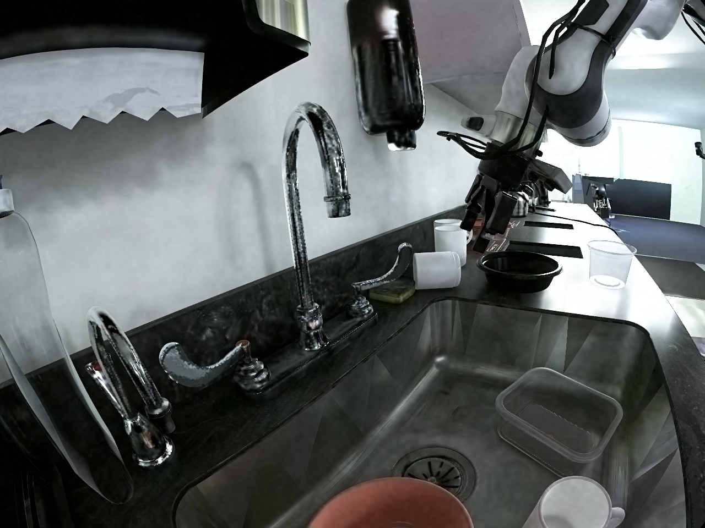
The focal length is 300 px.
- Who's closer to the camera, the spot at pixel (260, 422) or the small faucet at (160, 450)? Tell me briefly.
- The small faucet at (160, 450) is closer to the camera.
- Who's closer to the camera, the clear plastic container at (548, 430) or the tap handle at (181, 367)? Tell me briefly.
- The tap handle is closer to the camera.
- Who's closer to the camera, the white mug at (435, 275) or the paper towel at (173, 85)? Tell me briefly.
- The paper towel is closer to the camera.
